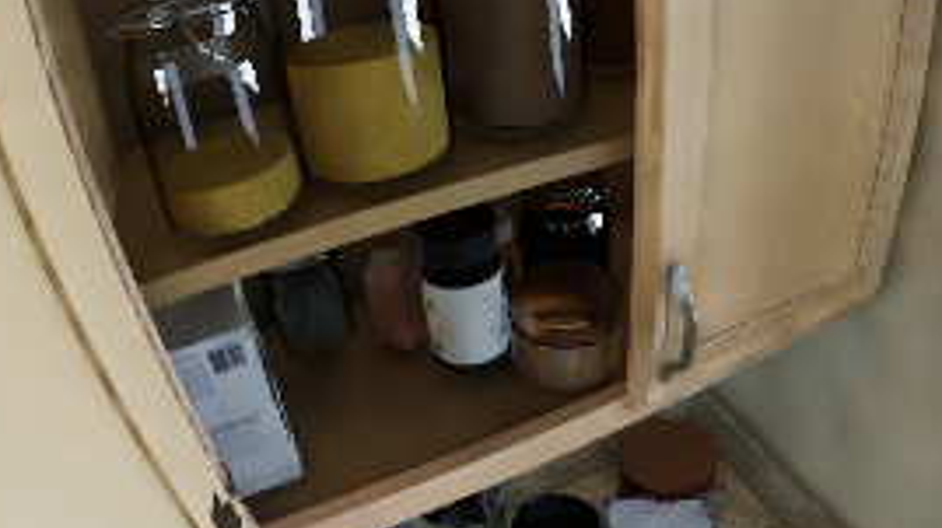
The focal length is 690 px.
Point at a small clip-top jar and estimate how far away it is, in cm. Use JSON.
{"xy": [218, 50], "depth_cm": 34.3}
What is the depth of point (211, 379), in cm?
47.4
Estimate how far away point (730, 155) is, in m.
0.50
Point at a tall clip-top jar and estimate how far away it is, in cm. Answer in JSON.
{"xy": [390, 64], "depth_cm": 39.7}
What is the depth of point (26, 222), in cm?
25.3
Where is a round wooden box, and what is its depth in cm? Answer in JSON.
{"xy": [583, 312], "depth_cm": 60.5}
